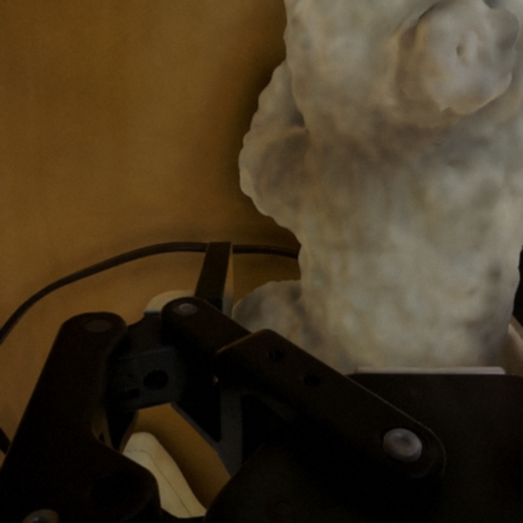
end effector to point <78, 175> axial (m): 0.034
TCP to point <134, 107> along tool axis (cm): 3.3
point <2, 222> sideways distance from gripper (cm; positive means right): -14.0
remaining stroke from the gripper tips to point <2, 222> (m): 0.036
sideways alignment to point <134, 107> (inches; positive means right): -3.2
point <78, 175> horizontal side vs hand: left
